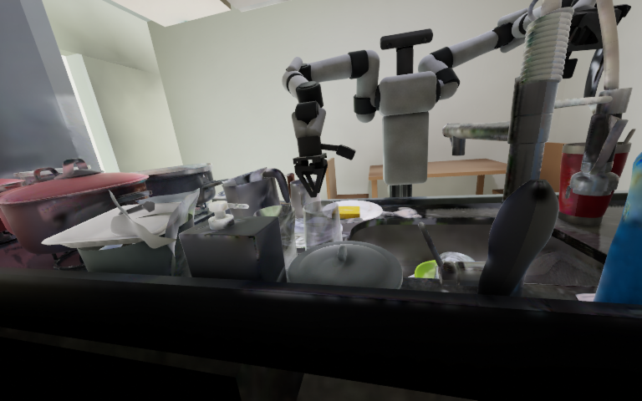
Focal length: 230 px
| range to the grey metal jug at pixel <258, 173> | 25.3in |
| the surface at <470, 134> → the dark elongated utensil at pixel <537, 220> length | 8.9in |
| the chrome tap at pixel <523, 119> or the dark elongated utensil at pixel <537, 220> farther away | the chrome tap |
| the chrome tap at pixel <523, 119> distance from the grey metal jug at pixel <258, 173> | 22.0in |
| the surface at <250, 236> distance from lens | 9.4in |
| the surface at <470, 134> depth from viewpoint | 13.4in |
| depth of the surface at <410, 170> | 36.5in |
